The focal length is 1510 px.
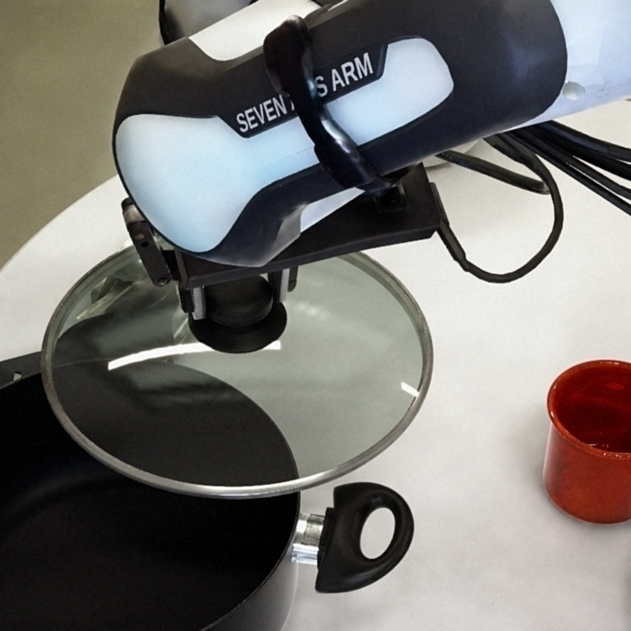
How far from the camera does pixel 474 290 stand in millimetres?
1240

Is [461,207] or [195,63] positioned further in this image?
[461,207]

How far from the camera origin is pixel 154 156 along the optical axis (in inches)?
24.19

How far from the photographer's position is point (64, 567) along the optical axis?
1026 mm

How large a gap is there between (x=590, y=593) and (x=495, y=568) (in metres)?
0.07

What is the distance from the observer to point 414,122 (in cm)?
51.0

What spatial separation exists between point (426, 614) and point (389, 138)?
1.811ft

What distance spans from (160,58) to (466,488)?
0.55 metres

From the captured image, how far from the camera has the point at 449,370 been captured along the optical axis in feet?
3.85

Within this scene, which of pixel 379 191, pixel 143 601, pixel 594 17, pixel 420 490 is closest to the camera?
pixel 594 17

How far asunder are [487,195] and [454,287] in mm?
125

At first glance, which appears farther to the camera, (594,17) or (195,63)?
(195,63)

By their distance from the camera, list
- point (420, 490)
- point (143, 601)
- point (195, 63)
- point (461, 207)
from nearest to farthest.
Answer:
point (195, 63)
point (143, 601)
point (420, 490)
point (461, 207)

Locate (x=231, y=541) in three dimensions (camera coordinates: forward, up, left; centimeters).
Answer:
(104.5, -15.6, 5.8)

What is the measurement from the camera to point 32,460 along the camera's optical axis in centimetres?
106.3

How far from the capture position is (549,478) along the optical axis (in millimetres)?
1068

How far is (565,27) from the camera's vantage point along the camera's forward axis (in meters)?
0.47

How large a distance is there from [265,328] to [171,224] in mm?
307

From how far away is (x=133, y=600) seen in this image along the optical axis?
100.7 cm

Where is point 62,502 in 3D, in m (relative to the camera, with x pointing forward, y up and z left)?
(1.068, -0.132, 0.179)

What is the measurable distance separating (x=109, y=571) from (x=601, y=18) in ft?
2.17

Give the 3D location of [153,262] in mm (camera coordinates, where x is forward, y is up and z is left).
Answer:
(867, 30, 93)

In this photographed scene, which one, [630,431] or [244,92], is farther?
[630,431]
